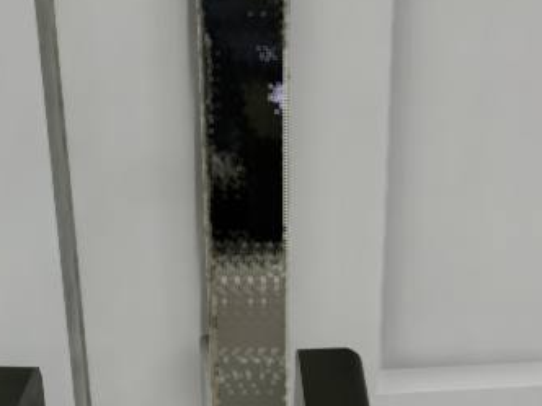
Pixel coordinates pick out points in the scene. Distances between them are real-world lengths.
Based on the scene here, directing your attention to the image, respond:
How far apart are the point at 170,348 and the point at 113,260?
0.021 metres

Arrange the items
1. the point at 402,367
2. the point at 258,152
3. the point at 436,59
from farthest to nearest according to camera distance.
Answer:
1. the point at 402,367
2. the point at 436,59
3. the point at 258,152

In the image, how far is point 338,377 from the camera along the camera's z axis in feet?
0.390

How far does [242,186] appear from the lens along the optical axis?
0.509ft

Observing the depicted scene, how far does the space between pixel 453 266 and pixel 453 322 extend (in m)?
0.012

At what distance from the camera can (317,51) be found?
0.180 metres

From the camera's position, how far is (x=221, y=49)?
5.77 inches

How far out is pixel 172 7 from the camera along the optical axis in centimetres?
17.5

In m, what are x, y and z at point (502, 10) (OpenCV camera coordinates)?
(0.040, -0.034, 0.188)

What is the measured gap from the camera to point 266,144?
0.153 meters

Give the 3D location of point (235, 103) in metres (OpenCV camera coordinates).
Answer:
(-0.005, -0.014, 0.150)

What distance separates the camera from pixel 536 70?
0.632 ft

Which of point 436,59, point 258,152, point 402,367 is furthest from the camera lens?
point 402,367

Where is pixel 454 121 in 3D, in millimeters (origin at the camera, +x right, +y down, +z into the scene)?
(33, -15, 195)

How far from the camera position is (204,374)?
195mm

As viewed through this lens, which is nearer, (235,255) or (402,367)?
(235,255)

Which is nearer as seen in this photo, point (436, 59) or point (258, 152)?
point (258, 152)

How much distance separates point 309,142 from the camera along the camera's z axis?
0.611 ft

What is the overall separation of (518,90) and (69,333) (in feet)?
0.307

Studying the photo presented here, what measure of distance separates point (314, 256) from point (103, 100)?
0.048m

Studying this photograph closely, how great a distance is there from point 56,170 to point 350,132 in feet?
0.172

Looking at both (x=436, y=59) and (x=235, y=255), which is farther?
(x=436, y=59)
